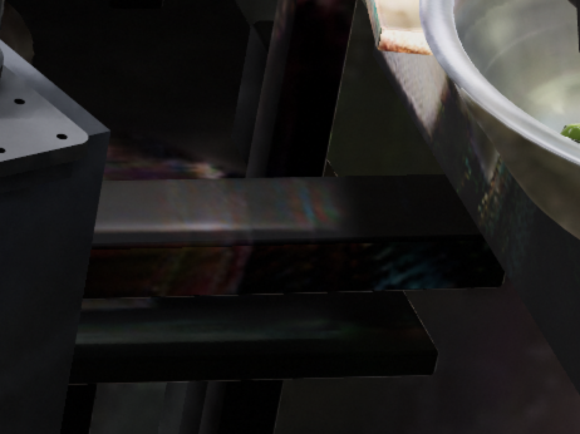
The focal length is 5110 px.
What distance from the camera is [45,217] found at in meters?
2.765

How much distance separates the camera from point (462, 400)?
3774 millimetres

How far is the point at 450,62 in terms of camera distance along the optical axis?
8.735 feet

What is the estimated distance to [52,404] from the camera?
111.92 inches

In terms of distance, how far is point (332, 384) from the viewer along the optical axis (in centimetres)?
373.1

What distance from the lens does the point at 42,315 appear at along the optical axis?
2.802 metres

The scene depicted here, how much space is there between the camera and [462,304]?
12.229 ft

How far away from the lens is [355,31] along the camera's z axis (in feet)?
11.729

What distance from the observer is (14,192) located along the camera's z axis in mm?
2741
